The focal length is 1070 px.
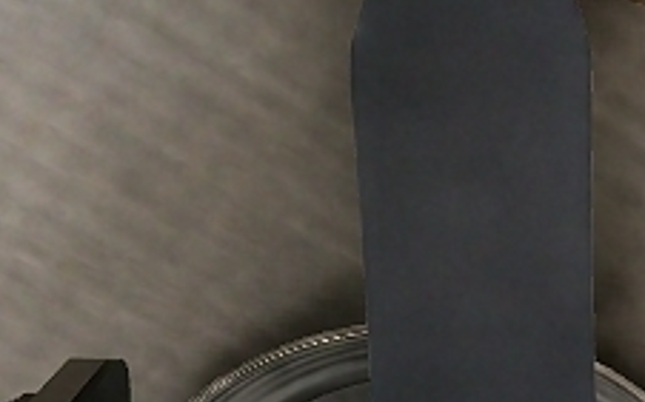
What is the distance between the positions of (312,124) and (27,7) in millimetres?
57

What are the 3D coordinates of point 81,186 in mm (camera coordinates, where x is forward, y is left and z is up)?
(217, 48, 3)

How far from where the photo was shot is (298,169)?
211 millimetres

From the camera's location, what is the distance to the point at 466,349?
17.5cm

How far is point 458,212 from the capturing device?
0.17m

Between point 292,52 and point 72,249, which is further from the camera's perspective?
point 72,249

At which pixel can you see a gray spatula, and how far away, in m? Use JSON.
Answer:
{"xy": [452, 292], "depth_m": 0.173}

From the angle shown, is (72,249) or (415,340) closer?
(415,340)

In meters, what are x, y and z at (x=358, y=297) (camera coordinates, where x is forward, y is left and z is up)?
(0.223, -0.008, -0.020)

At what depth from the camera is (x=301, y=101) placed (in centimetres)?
20.5

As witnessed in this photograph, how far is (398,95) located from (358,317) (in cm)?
7.1

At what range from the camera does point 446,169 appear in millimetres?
169

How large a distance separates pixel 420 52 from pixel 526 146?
22 mm

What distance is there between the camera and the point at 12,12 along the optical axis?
202mm

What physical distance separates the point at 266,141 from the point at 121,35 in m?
0.03

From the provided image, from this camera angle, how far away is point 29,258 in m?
0.23

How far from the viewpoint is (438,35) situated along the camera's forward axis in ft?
0.54
